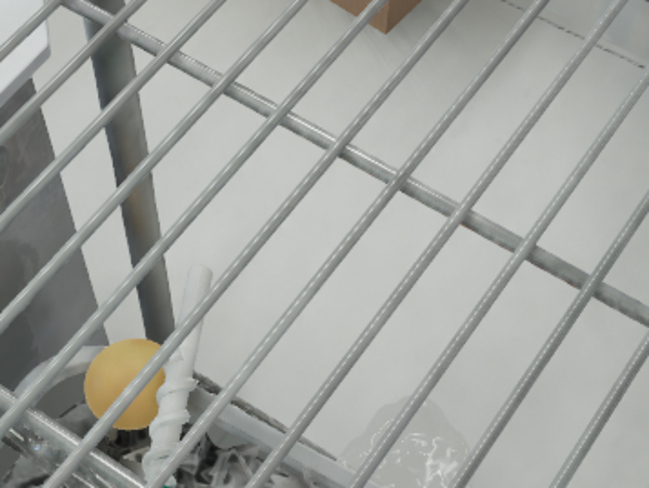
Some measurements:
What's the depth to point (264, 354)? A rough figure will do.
Depth: 13 inches.
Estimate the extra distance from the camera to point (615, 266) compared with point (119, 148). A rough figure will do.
19 inches farther.
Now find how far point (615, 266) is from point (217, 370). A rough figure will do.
Looks like 15 inches.
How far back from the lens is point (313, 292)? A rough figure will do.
Roughly 13 inches from the viewpoint.
